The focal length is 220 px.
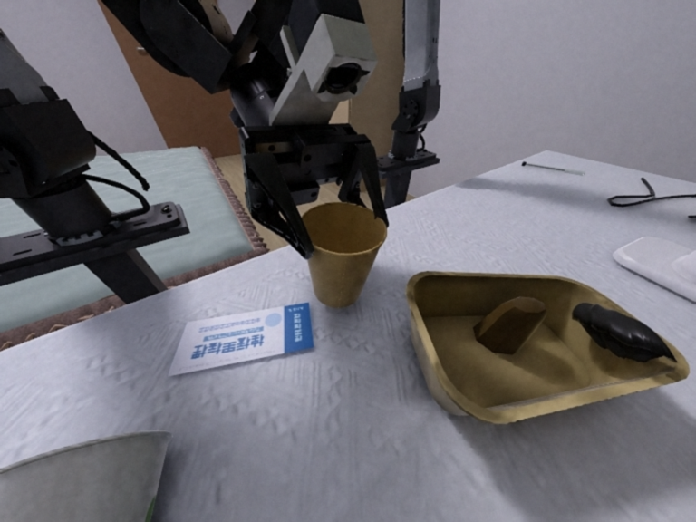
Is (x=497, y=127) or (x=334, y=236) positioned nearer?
(x=334, y=236)

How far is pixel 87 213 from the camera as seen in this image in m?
0.264

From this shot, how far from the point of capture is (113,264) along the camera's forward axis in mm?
309

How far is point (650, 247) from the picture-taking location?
313 mm

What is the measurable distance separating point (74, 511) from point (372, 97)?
2.131m

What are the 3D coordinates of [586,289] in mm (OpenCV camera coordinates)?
(211, 25, 193)

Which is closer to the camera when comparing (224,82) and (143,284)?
(224,82)

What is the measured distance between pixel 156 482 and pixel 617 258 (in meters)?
0.535

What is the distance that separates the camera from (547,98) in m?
1.179

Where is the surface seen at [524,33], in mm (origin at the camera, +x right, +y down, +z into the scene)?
(937, -1212, 1160)

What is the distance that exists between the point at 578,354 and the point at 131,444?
1.095 ft

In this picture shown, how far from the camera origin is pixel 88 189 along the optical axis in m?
0.265

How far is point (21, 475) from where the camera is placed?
92mm

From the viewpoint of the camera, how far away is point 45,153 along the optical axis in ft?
0.684

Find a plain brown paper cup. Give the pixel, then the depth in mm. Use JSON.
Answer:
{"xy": [337, 277], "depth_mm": 175}

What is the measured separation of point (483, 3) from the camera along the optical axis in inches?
48.94

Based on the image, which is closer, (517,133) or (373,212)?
(373,212)

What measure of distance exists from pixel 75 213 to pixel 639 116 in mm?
1868
